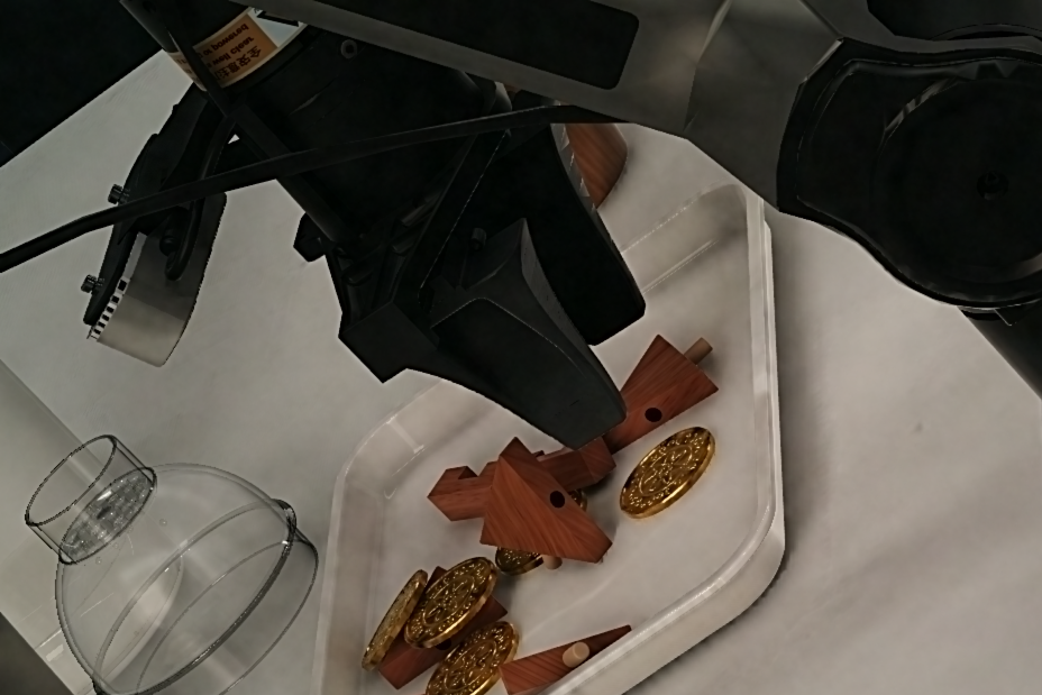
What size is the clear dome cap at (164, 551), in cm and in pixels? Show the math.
True size ≈ 9.3 cm
Opposite edges: (97, 436), (240, 680)
Apparent size = √((240 - 97)² + (680 - 436)²) = 283 px
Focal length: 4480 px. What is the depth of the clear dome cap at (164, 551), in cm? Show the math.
Distance from the camera = focal length · true size / apparent size = 4480 · 9.3 / 283 = 147.2 cm
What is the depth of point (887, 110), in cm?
94.9
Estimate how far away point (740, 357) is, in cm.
134.8
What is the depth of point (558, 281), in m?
1.319
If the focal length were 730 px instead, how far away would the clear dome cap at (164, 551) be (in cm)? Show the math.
Distance from the camera = focal length · true size / apparent size = 730 · 9.3 / 283 = 24.0 cm
